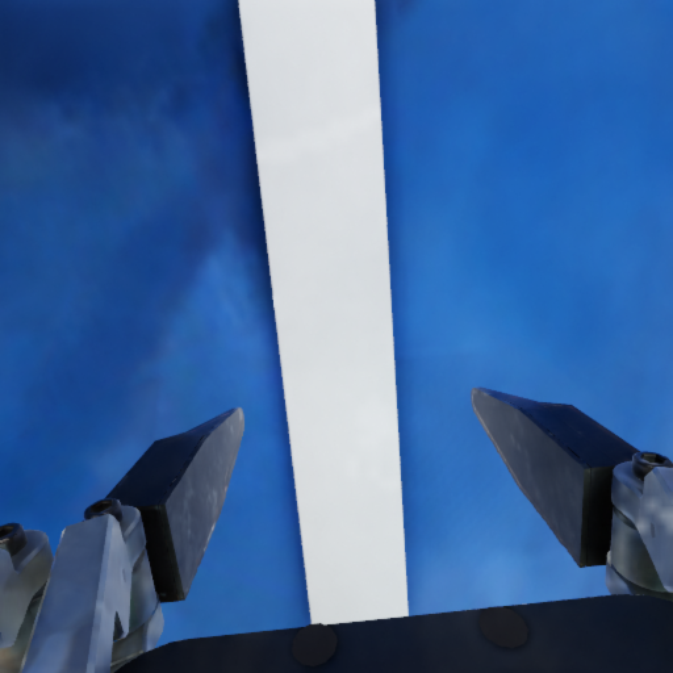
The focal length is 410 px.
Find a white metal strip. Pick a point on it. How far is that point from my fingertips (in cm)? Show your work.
Where the fingertips would meet: at (356, 401), depth ≈ 13.6 cm
White metal strip: at (342, 337), depth ≈ 16.6 cm
Ahead = object depth - fingertip depth = 16.6 - 13.6 = 3.0 cm
Right of the fingertips ≈ -0.4 cm
Down from the fingertips ≈ -2.1 cm
Total distance = √(ahead² + right² + down²) = √(3.0² + (-0.4)² + (-2.1)²) = 3.7 cm
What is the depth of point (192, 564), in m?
0.08
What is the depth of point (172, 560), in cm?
7.4
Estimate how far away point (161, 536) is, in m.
0.07
